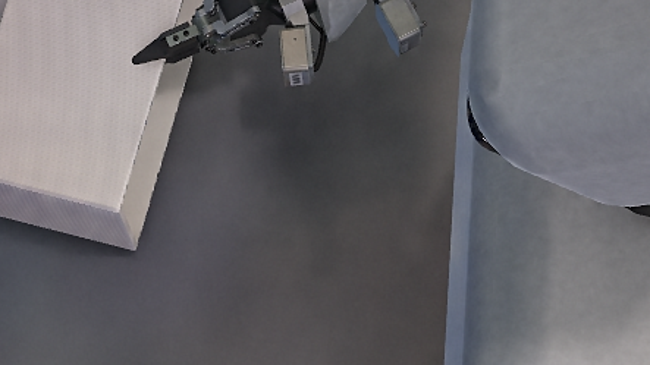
What depth does the camera see the spot at pixel 219,236 at, in cm?
170 cm

How far from the camera would you say the spot at pixel 206,3 is, in cm?
156 cm

How far does the camera sit from the spot at pixel 107,107, in cm?
156 cm

Does the spot at pixel 46,112 fall at a range of less than 300 cm from the camera?
yes

Say which is nearer to the lens: the spot at pixel 559,173 or the spot at pixel 184,263.
the spot at pixel 559,173

What's the camera depth reading for the spot at pixel 298,166, in cm?
172 cm

